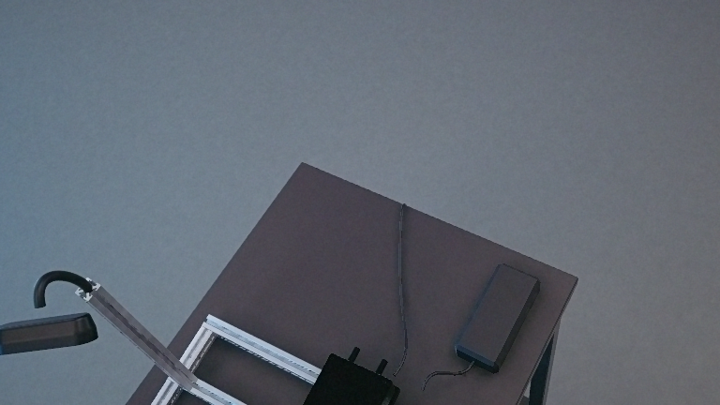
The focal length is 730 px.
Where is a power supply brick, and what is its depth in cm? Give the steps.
Location: (500, 323)
Endpoints: (474, 361), (520, 270)
Size in pixels = sqrt((520 - 474)^2 + (361 - 270)^2) = 102 px
Actual size ≈ 14.0 cm
Distance = focal length * actual size / size in pixels = 730 * 14.0 / 102 = 100.2 cm
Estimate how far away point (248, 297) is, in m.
1.069
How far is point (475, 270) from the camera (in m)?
1.034
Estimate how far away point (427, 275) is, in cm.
104.2
